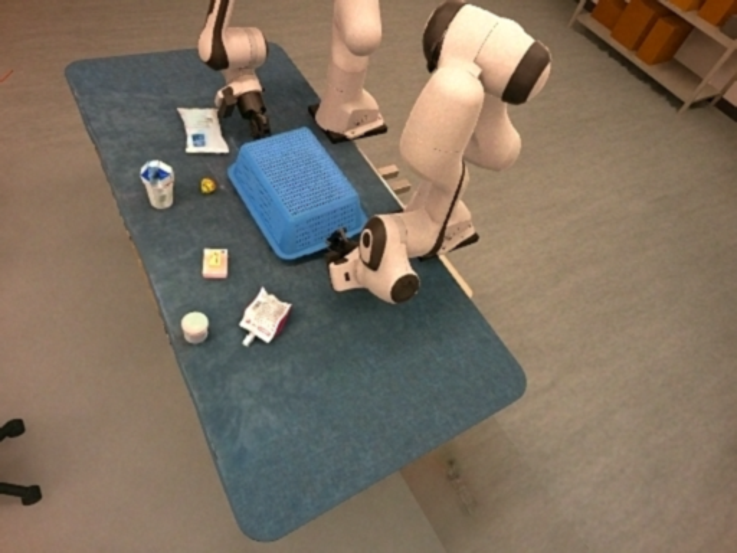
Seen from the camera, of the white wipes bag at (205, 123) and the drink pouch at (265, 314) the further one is the white wipes bag.
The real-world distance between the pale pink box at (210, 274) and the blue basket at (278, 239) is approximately 0.2 meters.
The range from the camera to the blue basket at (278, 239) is 1.3 meters.
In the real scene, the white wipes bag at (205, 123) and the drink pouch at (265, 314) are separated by 0.7 meters, point to point.
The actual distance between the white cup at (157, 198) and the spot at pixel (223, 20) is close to 0.5 meters.
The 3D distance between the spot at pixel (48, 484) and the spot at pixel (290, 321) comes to 1.0 meters.
